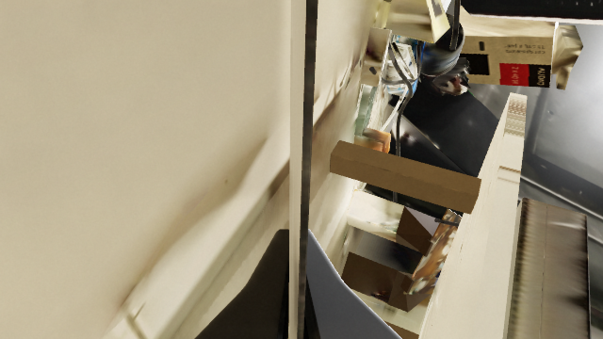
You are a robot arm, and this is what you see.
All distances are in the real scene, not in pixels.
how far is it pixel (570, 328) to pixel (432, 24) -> 0.372 meters or so.
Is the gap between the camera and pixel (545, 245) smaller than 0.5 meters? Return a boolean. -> true
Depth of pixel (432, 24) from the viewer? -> 0.495 meters or so.
